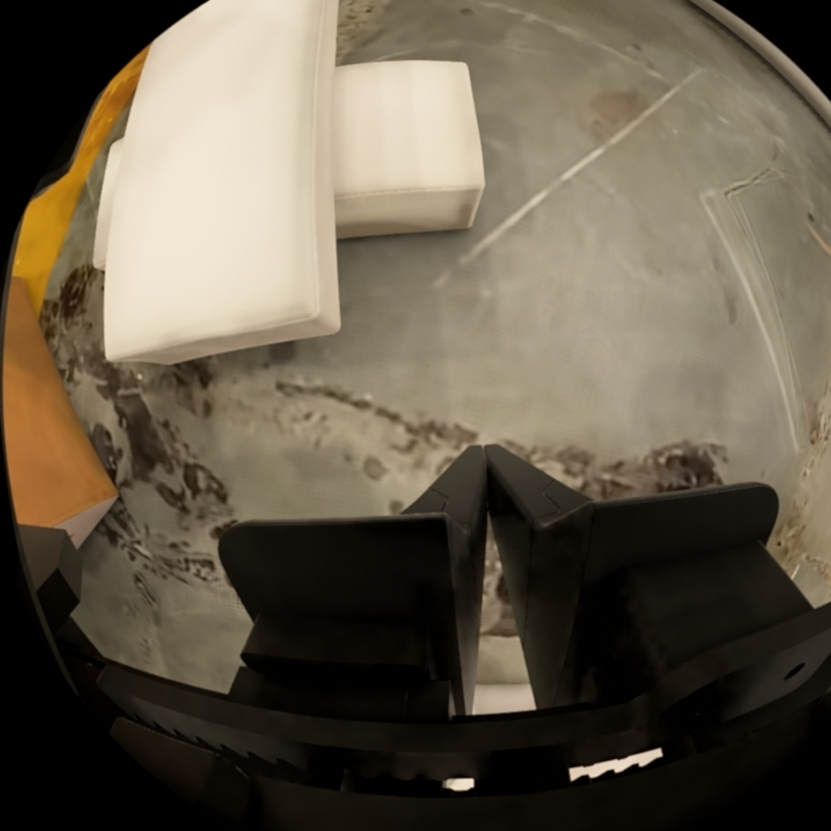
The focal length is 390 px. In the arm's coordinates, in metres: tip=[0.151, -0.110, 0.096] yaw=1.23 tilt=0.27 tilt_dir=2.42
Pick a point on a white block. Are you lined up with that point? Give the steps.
White block: at (232, 82)
Going straight down, the gripper lands at: (452, 419)
Error right in the picture ≈ -0.080 m
Error up in the picture ≈ 0.156 m
Picture right, in the arm's axes = (cos(yaw), sin(yaw)) = (cos(1.23), sin(1.23)) = (0.334, 0.942)
Picture up, in the arm's axes = (-sin(yaw), cos(yaw)) = (-0.942, 0.334)
Move = error right · picture right + error up · picture up = -0.080 · (0.334, 0.942) + 0.156 · (-0.942, 0.334) = (-0.174, -0.023) m
New position = tip + move = (0.151, -0.110) + (-0.174, -0.023) = (-0.023, -0.133) m
Distance to move = √((-0.174)² + (-0.023)²) = 0.176 m
Lined up (within 0.02 m)? 0.176 ≥ 0.02, so no
